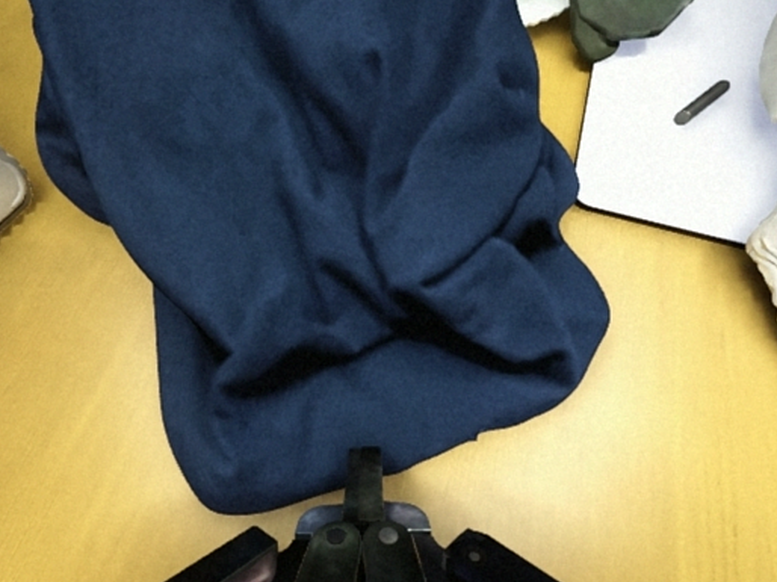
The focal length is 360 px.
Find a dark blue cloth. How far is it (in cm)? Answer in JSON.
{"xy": [216, 55], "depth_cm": 12.6}
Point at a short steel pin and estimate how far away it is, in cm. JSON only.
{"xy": [717, 89], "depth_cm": 17.8}
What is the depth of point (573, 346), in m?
0.127
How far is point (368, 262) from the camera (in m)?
0.124
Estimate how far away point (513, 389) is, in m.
0.136
